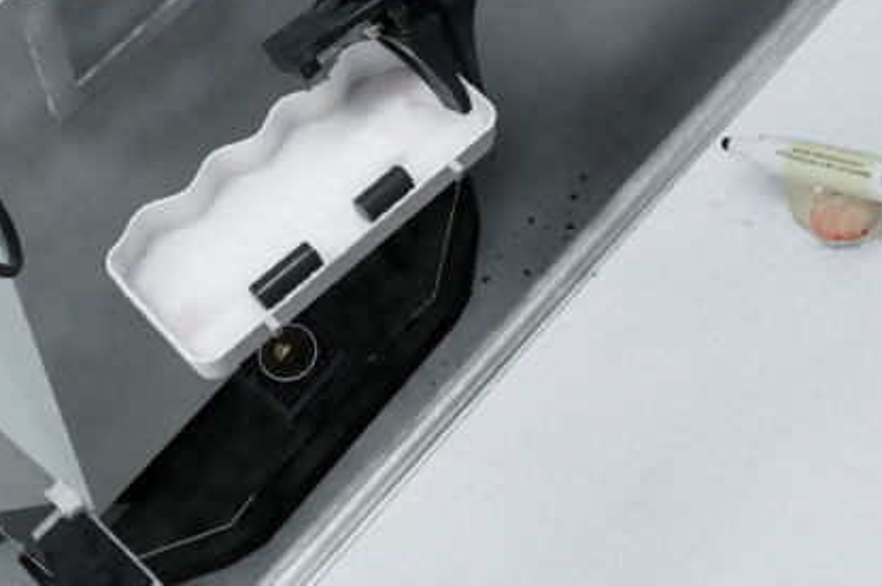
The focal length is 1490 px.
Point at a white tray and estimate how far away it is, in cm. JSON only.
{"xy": [330, 162], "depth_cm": 78.2}
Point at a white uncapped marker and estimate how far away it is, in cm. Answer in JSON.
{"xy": [834, 177], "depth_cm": 54.2}
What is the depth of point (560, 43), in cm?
160.2
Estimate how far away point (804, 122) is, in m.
0.629
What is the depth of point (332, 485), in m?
1.362
